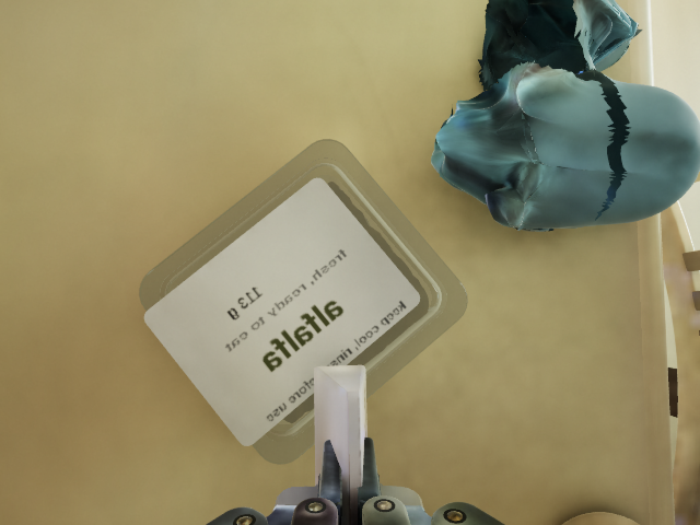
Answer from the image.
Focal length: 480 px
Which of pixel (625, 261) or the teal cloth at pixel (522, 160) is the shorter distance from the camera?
the teal cloth at pixel (522, 160)
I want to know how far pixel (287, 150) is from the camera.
about 0.322 m
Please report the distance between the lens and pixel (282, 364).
about 0.248 m
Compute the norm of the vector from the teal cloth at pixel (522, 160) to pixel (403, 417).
about 0.173 m
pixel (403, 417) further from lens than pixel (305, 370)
yes
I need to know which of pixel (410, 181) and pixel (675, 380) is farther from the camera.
pixel (675, 380)
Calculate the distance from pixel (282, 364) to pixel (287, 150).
about 0.149 m
